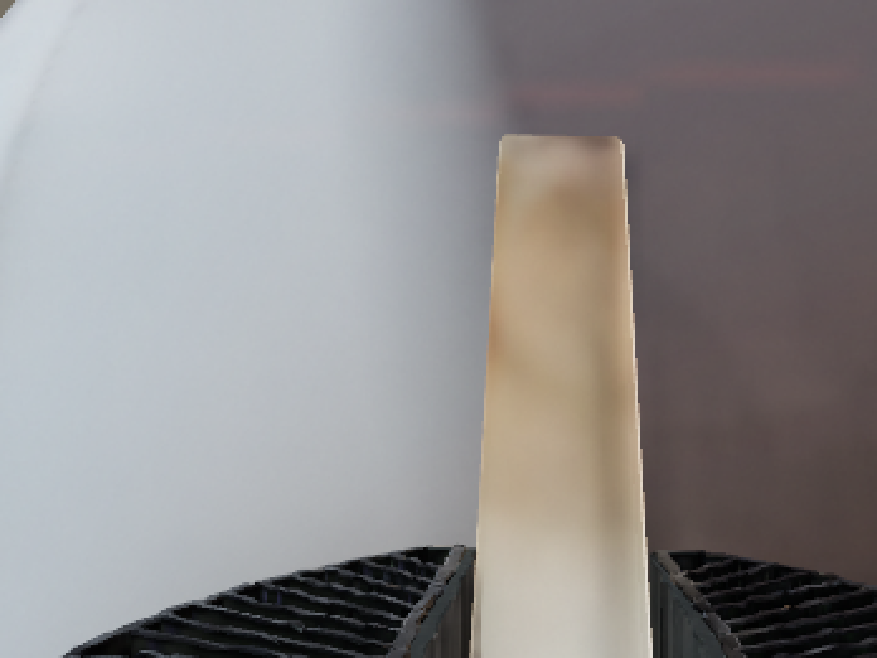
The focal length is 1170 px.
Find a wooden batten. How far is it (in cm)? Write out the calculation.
Location: (588, 555)
Opposite edges: (478, 504), (642, 504)
Apparent span = 642 − 478 = 164 px
Real span ≈ 1.7 cm
Distance from the camera = focal length × real span / apparent span = 1170 × 1.7 / 164 = 12.1 cm
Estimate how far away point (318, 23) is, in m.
0.28
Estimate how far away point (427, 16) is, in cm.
28.1
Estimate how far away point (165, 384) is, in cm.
20.3
